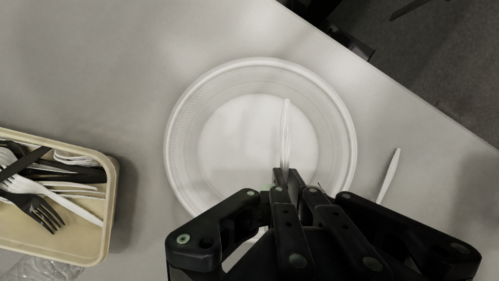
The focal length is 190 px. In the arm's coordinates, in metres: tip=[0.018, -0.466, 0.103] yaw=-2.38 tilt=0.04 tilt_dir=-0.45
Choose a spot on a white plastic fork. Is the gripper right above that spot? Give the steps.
White plastic fork: at (61, 160)
Spot straight below the gripper: (274, 152)
Error right in the image ≈ -0.257 m
Error up in the image ≈ -0.012 m
Image right, in the arm's axes = (cos(yaw), sin(yaw)) = (cos(-2.38), sin(-2.38)) = (-0.724, -0.690)
Image up, in the arm's axes = (-sin(yaw), cos(yaw)) = (0.690, -0.724)
Move = error right × image right + error up × image up = -0.257 × (-0.724, -0.690) + (-0.012) × (0.690, -0.724) = (0.178, 0.186) m
Goal = tip + move = (0.018, -0.466) + (0.178, 0.186) = (0.196, -0.280) m
Length of the move = √(0.178² + 0.186²) = 0.257 m
Lined up (within 0.02 m)? 0.257 ≥ 0.02, so no
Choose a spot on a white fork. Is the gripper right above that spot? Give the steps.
White fork: at (22, 182)
Spot straight below the gripper: (274, 152)
Error right in the image ≈ -0.307 m
Error up in the image ≈ -0.040 m
Image right, in the arm's axes = (cos(yaw), sin(yaw)) = (cos(-2.38), sin(-2.38)) = (-0.724, -0.690)
Image up, in the arm's axes = (-sin(yaw), cos(yaw)) = (0.690, -0.724)
Move = error right × image right + error up × image up = -0.307 × (-0.724, -0.690) + (-0.040) × (0.690, -0.724) = (0.195, 0.241) m
Goal = tip + move = (0.018, -0.466) + (0.195, 0.241) = (0.213, -0.225) m
Length of the move = √(0.195² + 0.241²) = 0.310 m
Lined up (within 0.02 m)? 0.310 ≥ 0.02, so no
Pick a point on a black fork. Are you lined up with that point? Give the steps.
Black fork: at (23, 202)
Spot straight below the gripper: (274, 152)
Error right in the image ≈ -0.313 m
Error up in the image ≈ -0.068 m
Image right, in the arm's axes = (cos(yaw), sin(yaw)) = (cos(-2.38), sin(-2.38)) = (-0.724, -0.690)
Image up, in the arm's axes = (-sin(yaw), cos(yaw)) = (0.690, -0.724)
Move = error right × image right + error up × image up = -0.313 × (-0.724, -0.690) + (-0.068) × (0.690, -0.724) = (0.180, 0.265) m
Goal = tip + move = (0.018, -0.466) + (0.180, 0.265) = (0.198, -0.201) m
Length of the move = √(0.180² + 0.265²) = 0.320 m
Lined up (within 0.02 m)? 0.320 ≥ 0.02, so no
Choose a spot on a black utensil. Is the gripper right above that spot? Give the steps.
Black utensil: at (100, 172)
Spot straight below the gripper: (274, 152)
Error right in the image ≈ -0.216 m
Error up in the image ≈ -0.028 m
Image right, in the arm's axes = (cos(yaw), sin(yaw)) = (cos(-2.38), sin(-2.38)) = (-0.724, -0.690)
Image up, in the arm's axes = (-sin(yaw), cos(yaw)) = (0.690, -0.724)
Move = error right × image right + error up × image up = -0.216 × (-0.724, -0.690) + (-0.028) × (0.690, -0.724) = (0.137, 0.169) m
Goal = tip + move = (0.018, -0.466) + (0.137, 0.169) = (0.155, -0.297) m
Length of the move = √(0.137² + 0.169²) = 0.218 m
Lined up (within 0.02 m)? 0.218 ≥ 0.02, so no
